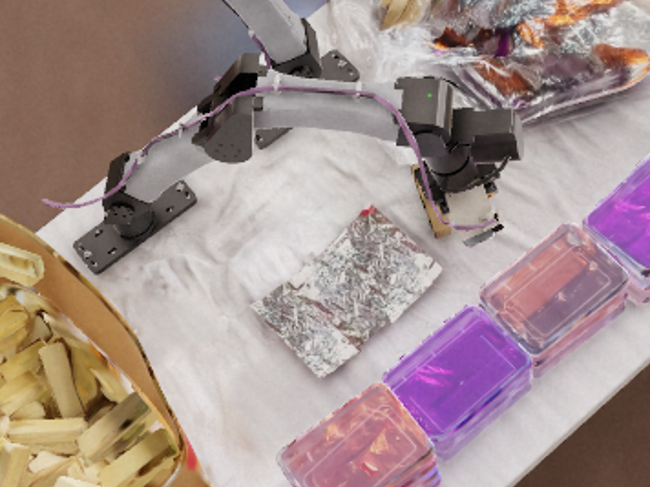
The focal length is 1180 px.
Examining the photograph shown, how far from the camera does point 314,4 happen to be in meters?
2.856

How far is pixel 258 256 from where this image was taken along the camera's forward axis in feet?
5.782

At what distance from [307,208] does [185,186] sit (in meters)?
0.197

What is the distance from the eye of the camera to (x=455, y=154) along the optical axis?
1517 mm

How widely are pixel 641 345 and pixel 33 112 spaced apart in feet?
5.688

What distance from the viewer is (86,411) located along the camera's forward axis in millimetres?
1629

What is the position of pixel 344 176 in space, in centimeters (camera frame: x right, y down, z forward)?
(2.9, -10.2, 180.3)

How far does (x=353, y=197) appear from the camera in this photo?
178.3cm

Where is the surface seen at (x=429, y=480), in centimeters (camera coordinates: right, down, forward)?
(13.0, 29.6, 148.8)

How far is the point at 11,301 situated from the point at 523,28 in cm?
83.7

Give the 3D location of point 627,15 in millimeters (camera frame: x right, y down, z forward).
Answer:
(429, -325, 1730)

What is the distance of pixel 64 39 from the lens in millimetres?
2935

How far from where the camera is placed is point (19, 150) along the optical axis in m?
2.799

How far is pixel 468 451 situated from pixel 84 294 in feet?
1.823

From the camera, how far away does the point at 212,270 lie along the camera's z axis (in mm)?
1763

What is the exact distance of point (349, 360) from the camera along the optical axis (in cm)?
166.4

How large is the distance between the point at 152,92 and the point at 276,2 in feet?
4.014
